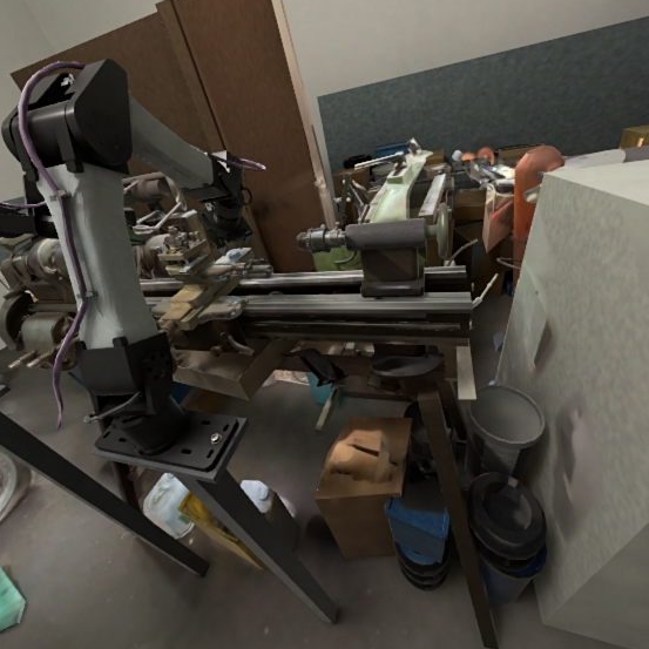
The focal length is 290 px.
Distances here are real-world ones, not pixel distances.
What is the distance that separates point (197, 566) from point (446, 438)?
119.9 centimetres

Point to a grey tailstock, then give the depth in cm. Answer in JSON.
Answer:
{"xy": [374, 245], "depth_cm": 52.7}

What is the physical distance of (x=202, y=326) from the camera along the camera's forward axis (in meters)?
0.683

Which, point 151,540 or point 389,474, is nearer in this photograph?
point 389,474

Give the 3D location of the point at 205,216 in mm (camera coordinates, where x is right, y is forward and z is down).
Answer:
(-278, 680, -259)

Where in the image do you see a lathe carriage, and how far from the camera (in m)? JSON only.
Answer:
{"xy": [188, 320], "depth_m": 0.625}

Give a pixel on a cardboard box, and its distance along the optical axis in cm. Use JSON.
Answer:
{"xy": [370, 460], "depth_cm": 93.5}

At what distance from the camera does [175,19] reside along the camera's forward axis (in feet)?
4.248

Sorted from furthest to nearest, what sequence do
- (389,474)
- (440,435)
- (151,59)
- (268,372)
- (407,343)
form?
(151,59)
(389,474)
(268,372)
(440,435)
(407,343)

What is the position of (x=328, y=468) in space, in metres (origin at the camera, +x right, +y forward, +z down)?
(0.019, 0.948, 0.454)

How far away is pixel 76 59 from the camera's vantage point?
161.8 centimetres

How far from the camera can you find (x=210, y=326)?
26.54 inches

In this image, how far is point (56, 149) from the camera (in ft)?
0.961

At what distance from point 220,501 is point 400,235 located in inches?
21.33

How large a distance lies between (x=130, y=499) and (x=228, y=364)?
3.388 feet

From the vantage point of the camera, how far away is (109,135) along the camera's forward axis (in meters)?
0.306

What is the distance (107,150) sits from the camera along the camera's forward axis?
0.303 metres

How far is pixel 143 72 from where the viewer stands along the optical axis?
155.5cm

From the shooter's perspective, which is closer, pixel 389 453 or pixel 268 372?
pixel 268 372

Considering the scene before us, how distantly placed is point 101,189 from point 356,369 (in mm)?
598
